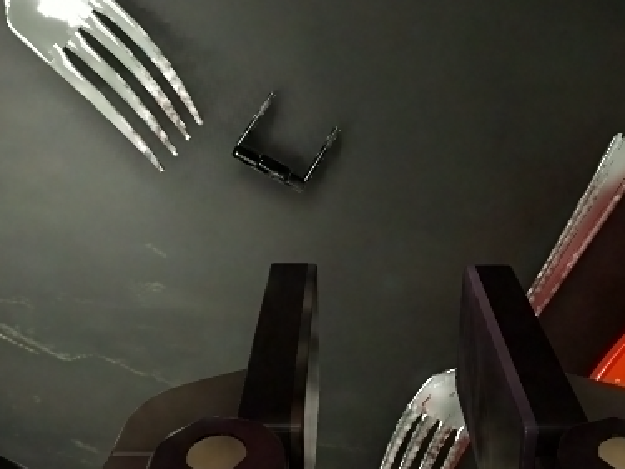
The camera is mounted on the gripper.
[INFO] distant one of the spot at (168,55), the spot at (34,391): the spot at (34,391)
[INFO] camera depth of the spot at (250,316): 0.221 m
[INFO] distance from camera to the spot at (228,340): 0.224 m
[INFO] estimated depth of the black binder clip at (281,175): 0.197 m
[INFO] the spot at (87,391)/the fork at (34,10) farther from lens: the spot at (87,391)
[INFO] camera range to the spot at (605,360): 0.173 m
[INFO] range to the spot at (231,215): 0.210 m
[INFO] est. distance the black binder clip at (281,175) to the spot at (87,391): 0.100 m
